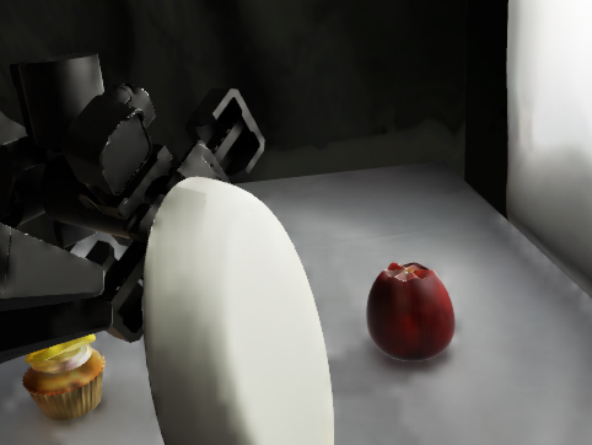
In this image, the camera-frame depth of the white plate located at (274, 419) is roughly 11.2 inches.
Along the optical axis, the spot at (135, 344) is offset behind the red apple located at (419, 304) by 4.0 inches.
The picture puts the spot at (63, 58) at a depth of 17.7 inches.
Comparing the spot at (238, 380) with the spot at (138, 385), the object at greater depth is the spot at (138, 385).
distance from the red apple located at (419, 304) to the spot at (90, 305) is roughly 12.7 inches
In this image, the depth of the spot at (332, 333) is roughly 24.1 inches.
